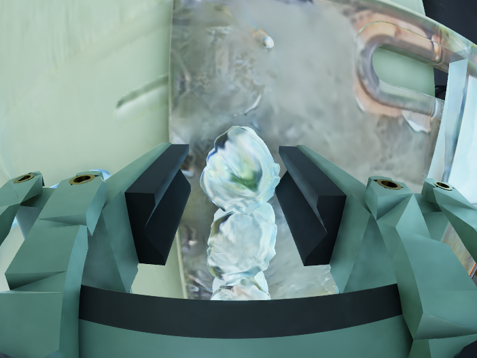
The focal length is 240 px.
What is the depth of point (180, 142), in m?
0.113
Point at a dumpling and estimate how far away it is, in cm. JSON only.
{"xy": [234, 167], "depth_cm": 9.4}
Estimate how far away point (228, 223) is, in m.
0.108
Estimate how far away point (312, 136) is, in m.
0.115
